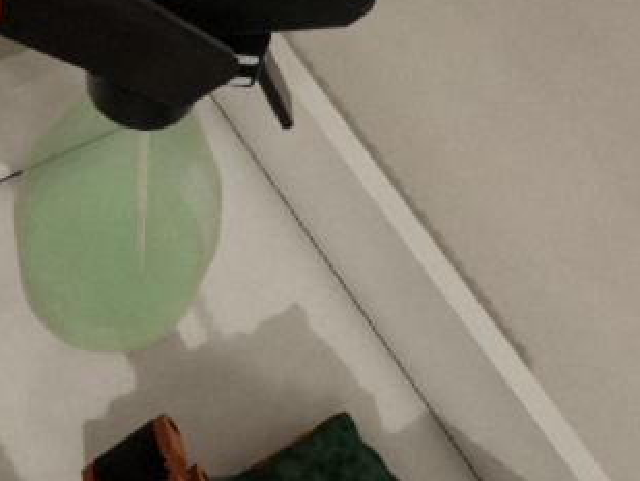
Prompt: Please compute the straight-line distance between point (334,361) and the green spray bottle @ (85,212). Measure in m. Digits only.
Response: 0.160

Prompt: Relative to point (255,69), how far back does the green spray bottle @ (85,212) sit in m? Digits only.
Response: 0.041

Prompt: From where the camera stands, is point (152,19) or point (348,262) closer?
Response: point (152,19)

